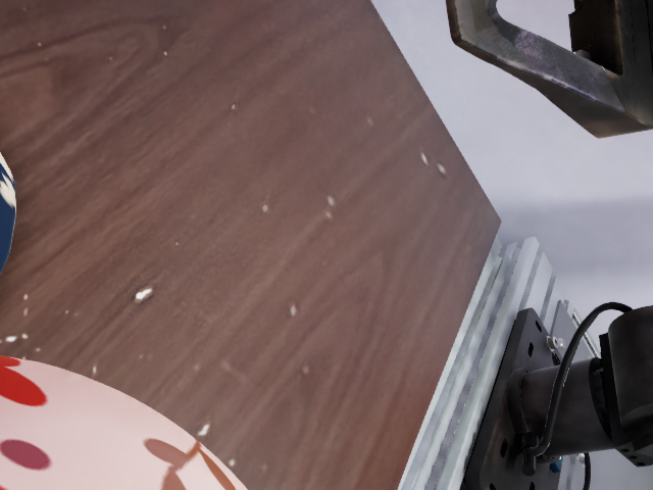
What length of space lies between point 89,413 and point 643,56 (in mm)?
186

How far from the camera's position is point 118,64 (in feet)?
1.053

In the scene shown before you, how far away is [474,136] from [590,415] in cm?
29.4

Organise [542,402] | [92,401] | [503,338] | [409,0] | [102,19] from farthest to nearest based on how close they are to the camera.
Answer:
[409,0] → [503,338] → [542,402] → [102,19] → [92,401]

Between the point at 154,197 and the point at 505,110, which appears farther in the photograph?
the point at 505,110

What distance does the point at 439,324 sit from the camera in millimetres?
472

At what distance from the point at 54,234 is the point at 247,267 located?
0.342ft

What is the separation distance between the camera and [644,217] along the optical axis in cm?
61.9

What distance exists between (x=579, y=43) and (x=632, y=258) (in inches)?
19.31

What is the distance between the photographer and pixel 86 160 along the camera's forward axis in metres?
0.288

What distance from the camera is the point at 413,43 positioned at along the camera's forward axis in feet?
2.052

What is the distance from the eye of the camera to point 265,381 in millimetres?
327

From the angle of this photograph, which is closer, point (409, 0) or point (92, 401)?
point (92, 401)

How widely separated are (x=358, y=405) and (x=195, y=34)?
22.5 cm

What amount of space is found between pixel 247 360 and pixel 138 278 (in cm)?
6.8

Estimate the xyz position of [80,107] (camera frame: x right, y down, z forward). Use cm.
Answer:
(-10.9, -6.0, 29.5)

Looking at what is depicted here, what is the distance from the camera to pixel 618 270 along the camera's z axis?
653 mm

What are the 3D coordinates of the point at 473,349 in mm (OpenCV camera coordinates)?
(115, 82, 531)

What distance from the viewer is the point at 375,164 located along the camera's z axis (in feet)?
1.565

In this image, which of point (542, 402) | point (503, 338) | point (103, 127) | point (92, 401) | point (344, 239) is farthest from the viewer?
point (503, 338)

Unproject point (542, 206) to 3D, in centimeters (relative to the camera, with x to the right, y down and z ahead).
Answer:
(20.7, -3.7, 65.3)

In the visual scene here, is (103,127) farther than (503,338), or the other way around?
(503,338)

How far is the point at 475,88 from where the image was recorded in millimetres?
623
